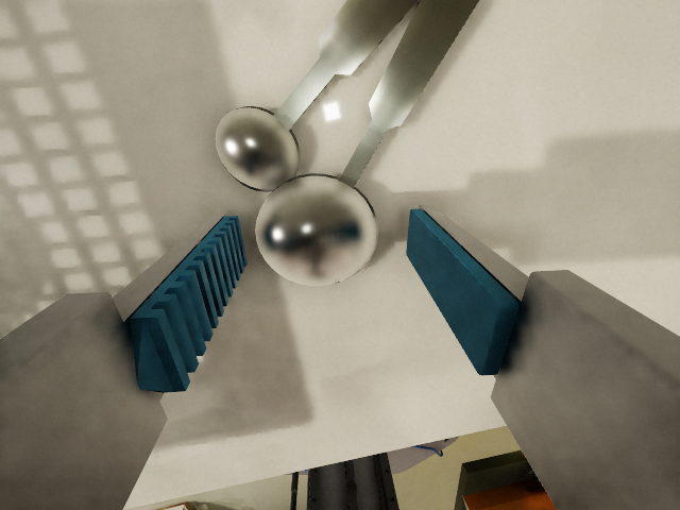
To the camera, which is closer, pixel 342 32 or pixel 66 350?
pixel 66 350

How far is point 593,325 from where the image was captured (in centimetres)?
3.1

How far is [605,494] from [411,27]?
0.324ft

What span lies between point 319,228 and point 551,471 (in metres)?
0.07

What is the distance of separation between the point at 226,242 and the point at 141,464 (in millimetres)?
46

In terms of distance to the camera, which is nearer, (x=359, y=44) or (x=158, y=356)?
(x=158, y=356)

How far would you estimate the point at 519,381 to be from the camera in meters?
0.04

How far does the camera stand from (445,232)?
68 mm

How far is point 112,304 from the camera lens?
0.04 metres

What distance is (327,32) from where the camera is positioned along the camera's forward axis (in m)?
0.08

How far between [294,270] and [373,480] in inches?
22.29

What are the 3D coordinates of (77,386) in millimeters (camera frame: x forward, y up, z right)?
(32, -15, -30)

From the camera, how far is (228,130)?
77mm

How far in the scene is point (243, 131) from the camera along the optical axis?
0.253 feet

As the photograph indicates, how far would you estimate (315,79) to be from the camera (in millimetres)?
81

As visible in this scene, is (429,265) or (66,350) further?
(429,265)

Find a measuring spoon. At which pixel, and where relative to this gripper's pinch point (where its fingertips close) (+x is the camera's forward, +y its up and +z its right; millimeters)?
(323, 211), offset (-8, 6, 0)

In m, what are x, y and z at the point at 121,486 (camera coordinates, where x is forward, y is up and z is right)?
(0.038, -0.031, -0.029)
